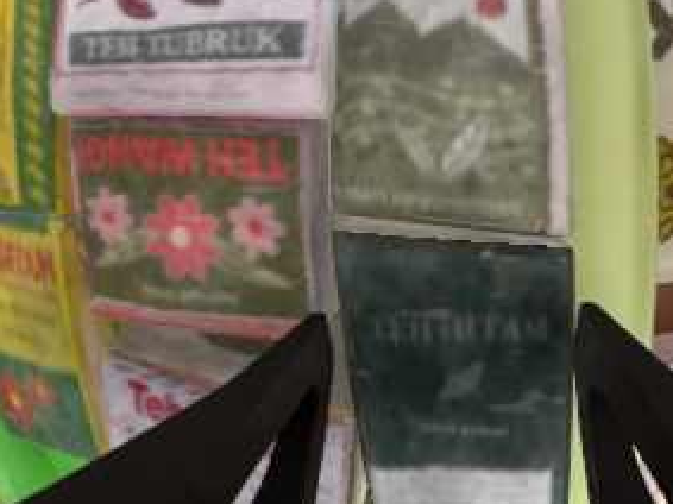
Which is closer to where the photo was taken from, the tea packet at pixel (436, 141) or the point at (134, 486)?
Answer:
the point at (134, 486)
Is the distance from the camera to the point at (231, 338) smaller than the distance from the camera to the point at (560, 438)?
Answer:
no
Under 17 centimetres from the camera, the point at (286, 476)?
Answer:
yes
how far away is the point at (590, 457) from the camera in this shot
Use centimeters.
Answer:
~9.1 centimetres
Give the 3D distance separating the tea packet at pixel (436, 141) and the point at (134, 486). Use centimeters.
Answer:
~8.5 centimetres
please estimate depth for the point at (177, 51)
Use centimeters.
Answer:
~11.5 centimetres
